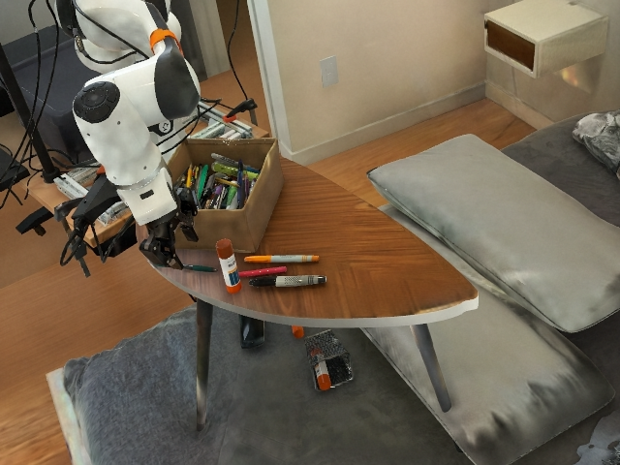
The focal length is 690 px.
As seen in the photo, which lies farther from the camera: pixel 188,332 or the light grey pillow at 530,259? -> Pixel 188,332.
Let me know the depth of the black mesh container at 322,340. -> Approx. 161 cm.
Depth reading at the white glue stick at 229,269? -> Approx. 118 cm.
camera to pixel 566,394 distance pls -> Approx. 140 cm.
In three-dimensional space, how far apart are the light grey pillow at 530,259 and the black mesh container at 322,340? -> Approx. 50 cm.
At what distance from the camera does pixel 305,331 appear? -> Approx. 173 cm.
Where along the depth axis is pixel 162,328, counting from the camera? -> Approx. 182 cm.
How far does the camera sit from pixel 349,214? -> Approx. 133 cm.
